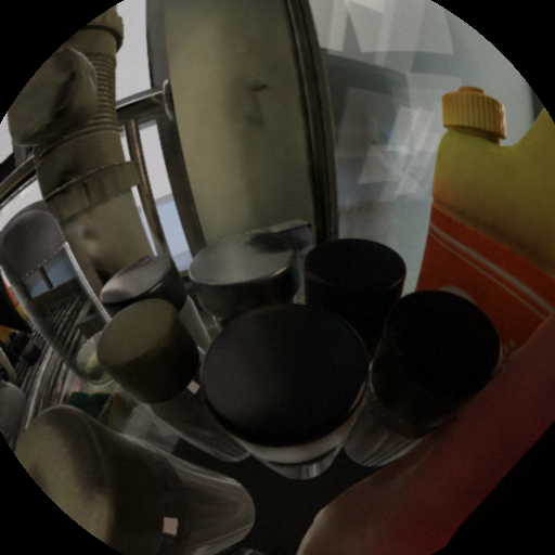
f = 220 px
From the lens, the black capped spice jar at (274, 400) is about 3.7 centimetres away.
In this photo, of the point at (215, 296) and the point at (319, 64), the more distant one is the point at (319, 64).
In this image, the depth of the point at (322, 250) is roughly 8.4 centimetres.
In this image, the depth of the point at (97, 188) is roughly 14.5 centimetres.
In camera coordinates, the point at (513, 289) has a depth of 4.4 centimetres.
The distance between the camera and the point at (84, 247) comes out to 16.2 centimetres.
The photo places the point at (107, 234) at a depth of 17.6 centimetres.
